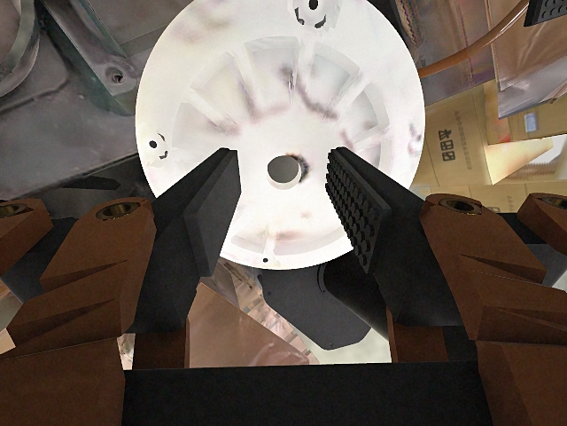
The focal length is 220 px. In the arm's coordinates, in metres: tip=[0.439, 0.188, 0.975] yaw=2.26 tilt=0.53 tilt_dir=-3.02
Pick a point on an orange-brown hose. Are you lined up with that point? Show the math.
Orange-brown hose: at (515, 15)
Where the gripper would land: (218, 191)
Gap right in the image: about 0.214 m
Gap up in the image: about 0.134 m
Image right, in the arm's axes = (cos(yaw), sin(yaw)) = (cos(2.26), sin(2.26)) = (-0.636, 0.772)
Image up, in the arm's axes = (-sin(yaw), cos(yaw)) = (-0.772, -0.636)
Move = gap right * image right + gap up * image up = 0.214 * (-0.636, 0.772) + 0.134 * (-0.772, -0.636) = (-0.240, 0.080) m
New position = tip + move = (0.439, 0.188) + (-0.240, 0.080) = (0.199, 0.268) m
Distance to move = sqrt((-0.240)^2 + 0.080^2) = 0.253 m
Lined up (within 0.02 m)? 0.253 >= 0.02, so no
